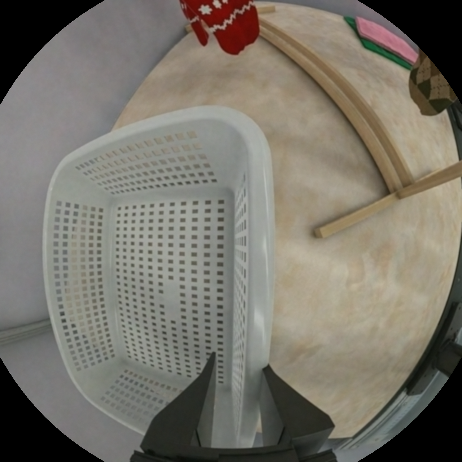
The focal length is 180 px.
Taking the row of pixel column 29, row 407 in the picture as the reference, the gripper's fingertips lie above it.
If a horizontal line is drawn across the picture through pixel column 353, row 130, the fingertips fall below it.
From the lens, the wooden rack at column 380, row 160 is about 165 mm away.
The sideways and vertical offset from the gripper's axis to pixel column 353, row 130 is 170 mm right and 240 mm up.
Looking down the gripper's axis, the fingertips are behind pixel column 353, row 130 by 62 mm.
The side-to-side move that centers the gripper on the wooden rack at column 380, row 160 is 188 mm right.
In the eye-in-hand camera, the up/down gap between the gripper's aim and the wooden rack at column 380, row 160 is 187 mm up.
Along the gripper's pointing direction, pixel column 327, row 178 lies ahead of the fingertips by 72 mm.
